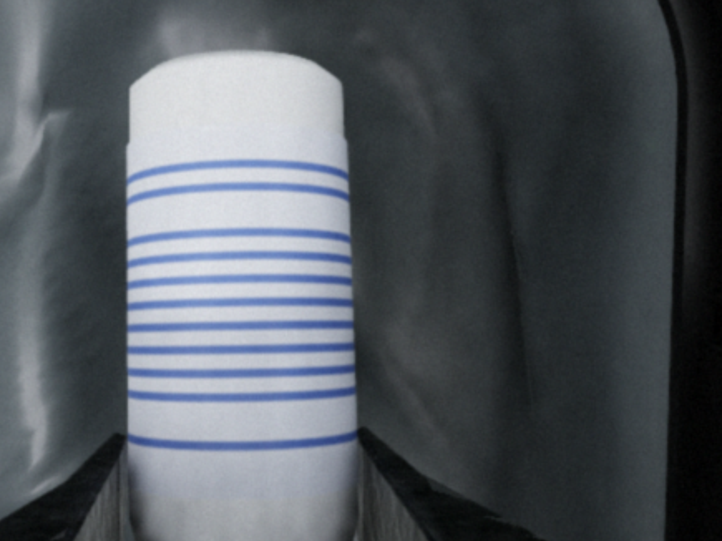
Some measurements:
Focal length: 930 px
Compute the depth of the white bottle @ (273,415) in camera coordinates.
(A) 26.4 cm (B) 15.2 cm
-> B
Tell me the distance from the camera to the point at (528,478).
(A) 75.9 cm (B) 133.4 cm (C) 43.2 cm (D) 24.6 cm
-> D
Kindly provide the distance between the point at (566,349) and the white bottle @ (273,415).
(A) 31.1 cm (B) 16.8 cm (C) 9.1 cm
-> C
Is it the point at (349,80) or the point at (568,244) that's closer to the camera?
(A) the point at (349,80) (B) the point at (568,244)
-> B
Which of the point at (292,488) and the point at (566,349) is at the greater distance from the camera?
(A) the point at (566,349) (B) the point at (292,488)
-> A
How far apart are the point at (528,478) and the point at (568,244) in real space, point to point?
(A) 6.4 cm (B) 3.7 cm (C) 19.1 cm (D) 11.1 cm
-> A
